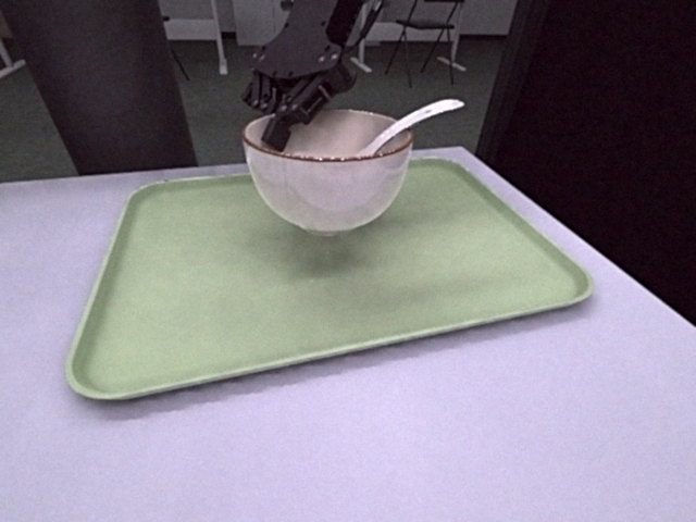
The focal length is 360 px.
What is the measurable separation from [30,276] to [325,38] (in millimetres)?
293

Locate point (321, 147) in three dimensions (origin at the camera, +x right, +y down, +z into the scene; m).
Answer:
(-0.022, -0.094, 0.300)

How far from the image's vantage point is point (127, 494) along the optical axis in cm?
17.5

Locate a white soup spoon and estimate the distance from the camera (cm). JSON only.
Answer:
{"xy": [442, 109], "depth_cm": 23.8}

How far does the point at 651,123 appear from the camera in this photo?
0.970 metres

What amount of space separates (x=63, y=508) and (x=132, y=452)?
0.032 meters

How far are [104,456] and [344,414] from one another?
12.6 centimetres

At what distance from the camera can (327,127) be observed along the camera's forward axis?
29.4 cm

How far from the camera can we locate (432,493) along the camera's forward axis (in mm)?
180

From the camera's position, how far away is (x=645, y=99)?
98.9 centimetres

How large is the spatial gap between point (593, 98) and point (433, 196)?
1.062 m

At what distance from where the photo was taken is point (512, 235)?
1.153ft

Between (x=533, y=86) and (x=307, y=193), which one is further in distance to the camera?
(x=533, y=86)

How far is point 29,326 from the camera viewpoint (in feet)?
0.825

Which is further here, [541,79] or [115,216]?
[541,79]

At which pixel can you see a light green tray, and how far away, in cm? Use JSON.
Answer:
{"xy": [173, 240], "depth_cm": 32.8}

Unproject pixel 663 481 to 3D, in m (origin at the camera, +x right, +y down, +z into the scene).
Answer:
(0.163, 0.113, 0.187)

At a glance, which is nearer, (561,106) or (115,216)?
(115,216)

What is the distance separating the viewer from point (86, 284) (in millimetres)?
285
